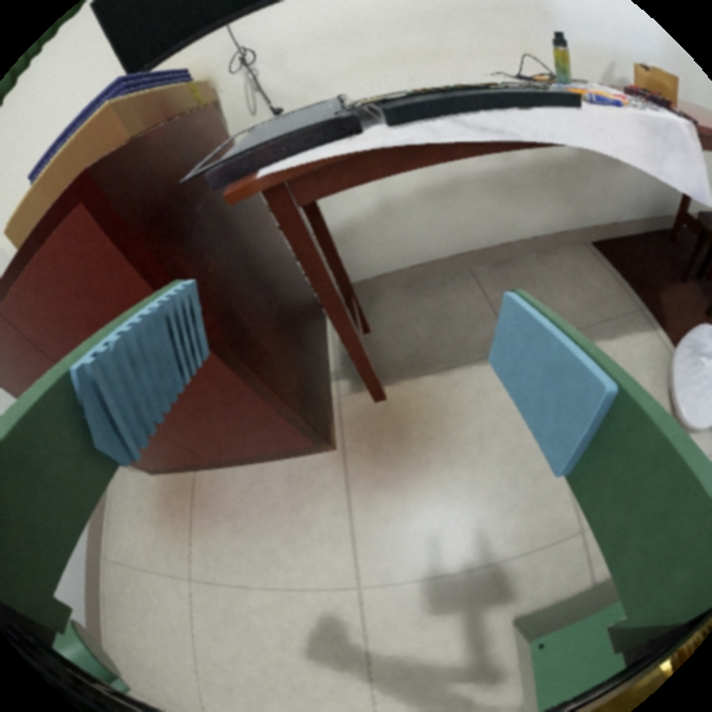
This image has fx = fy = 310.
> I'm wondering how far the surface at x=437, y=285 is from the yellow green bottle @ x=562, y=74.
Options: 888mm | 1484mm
888mm
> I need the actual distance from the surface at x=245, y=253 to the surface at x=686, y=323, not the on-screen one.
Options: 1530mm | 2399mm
1530mm
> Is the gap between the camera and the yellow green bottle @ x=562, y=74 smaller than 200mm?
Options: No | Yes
No
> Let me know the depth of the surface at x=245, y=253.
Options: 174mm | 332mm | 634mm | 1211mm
634mm
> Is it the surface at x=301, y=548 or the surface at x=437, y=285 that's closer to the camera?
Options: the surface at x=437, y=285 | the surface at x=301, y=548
the surface at x=301, y=548
